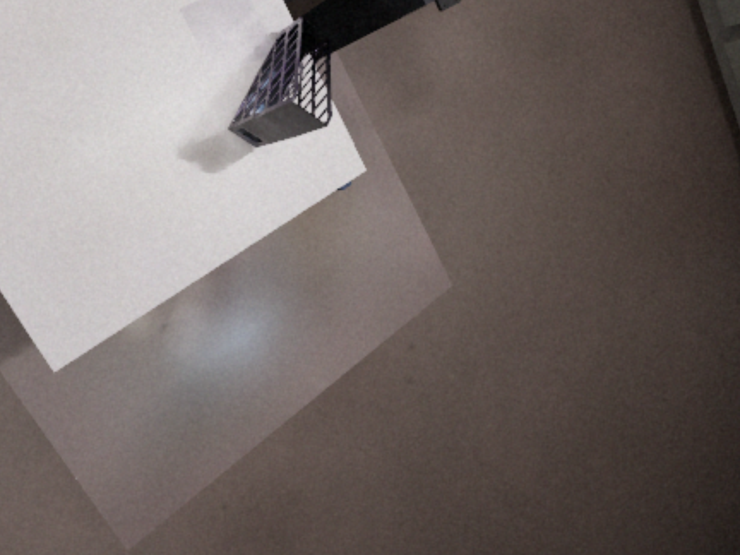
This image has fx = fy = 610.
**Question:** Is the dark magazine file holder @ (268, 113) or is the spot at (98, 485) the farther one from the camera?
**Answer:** The spot at (98, 485).

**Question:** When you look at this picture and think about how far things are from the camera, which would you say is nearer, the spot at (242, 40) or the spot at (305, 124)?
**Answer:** The spot at (305, 124).

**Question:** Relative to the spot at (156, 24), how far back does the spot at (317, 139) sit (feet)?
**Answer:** 0.7 ft.

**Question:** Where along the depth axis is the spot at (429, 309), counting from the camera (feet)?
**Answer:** 8.1 ft.

